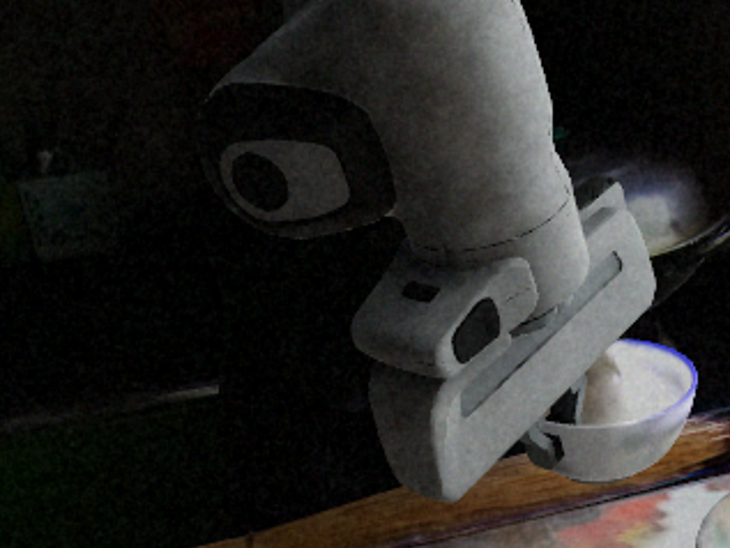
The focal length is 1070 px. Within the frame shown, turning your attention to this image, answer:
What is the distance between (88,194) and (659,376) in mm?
1202

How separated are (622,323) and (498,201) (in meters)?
0.156

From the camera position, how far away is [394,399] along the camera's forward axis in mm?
525

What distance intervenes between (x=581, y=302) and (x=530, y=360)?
51 millimetres

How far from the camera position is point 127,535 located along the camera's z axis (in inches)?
55.11

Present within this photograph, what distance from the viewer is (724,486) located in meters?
0.778

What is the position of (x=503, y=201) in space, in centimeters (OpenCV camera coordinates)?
(6.5, -3.4, 49.7)

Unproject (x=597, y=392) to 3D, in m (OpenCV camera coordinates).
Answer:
(0.154, 0.079, 0.696)

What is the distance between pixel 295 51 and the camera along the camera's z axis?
0.500 m

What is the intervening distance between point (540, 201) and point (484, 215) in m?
0.028

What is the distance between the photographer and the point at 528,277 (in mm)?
510

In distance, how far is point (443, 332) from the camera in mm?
493

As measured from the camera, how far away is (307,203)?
1.686 ft

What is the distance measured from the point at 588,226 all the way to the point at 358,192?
0.153 meters

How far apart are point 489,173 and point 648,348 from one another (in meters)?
0.245

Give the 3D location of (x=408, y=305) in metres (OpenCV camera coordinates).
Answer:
(0.022, 0.015, 0.517)

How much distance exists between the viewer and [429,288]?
51.5cm

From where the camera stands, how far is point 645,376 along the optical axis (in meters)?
0.679
